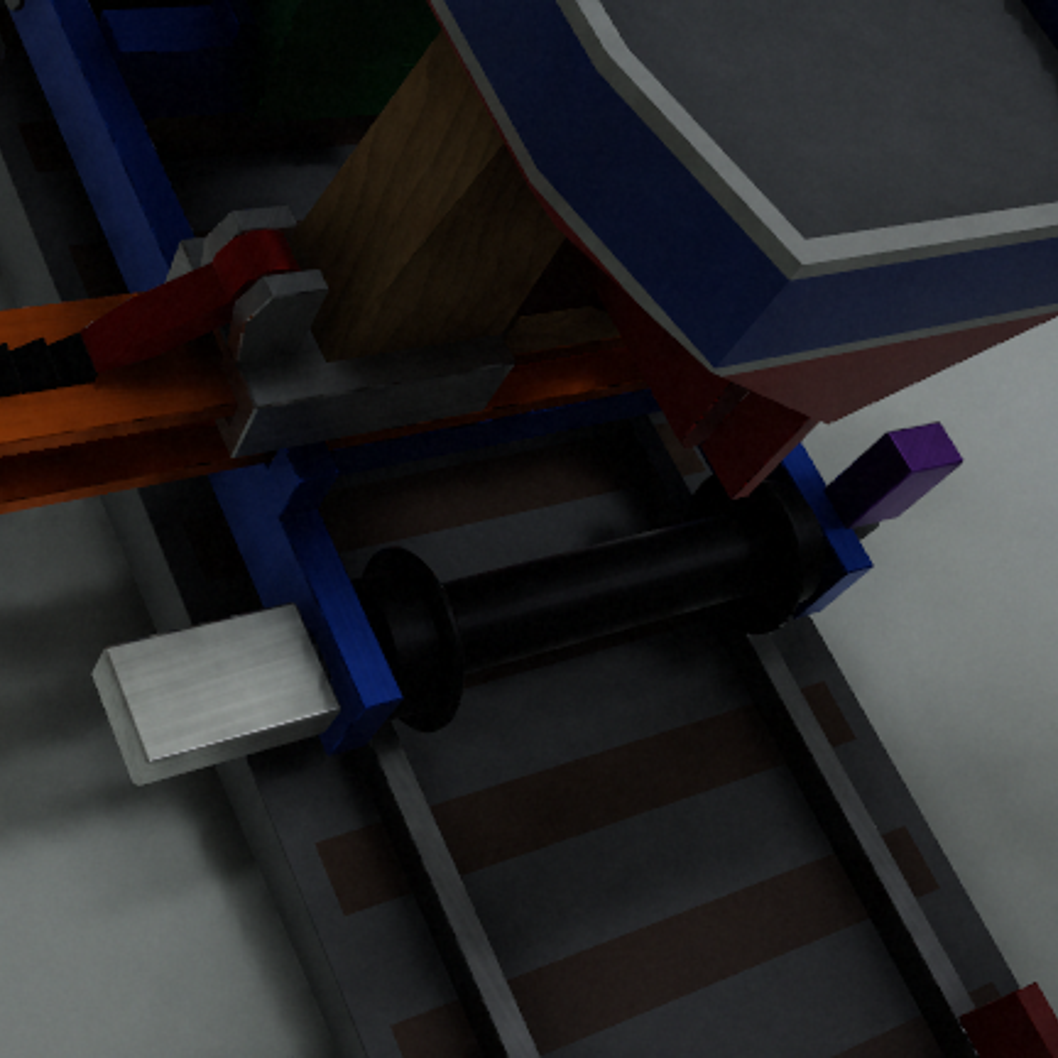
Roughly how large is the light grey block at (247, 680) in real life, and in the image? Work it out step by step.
True size ≈ 3.8 cm
Endpoints: (109, 720), (322, 659)
Size in the image = √((322 − 109)² + (720 − 659)²) = 222 px
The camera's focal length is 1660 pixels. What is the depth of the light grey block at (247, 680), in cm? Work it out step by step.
Distance from the camera = focal length × true size / size in the image = 1660 × 3.8 / 222 = 28.4 cm
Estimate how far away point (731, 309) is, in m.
0.21
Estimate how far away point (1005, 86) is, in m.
0.25
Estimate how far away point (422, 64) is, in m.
0.24
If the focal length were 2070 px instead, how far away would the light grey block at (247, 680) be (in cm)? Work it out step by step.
Distance from the camera = focal length × true size / size in the image = 2070 × 3.8 / 222 = 35.4 cm
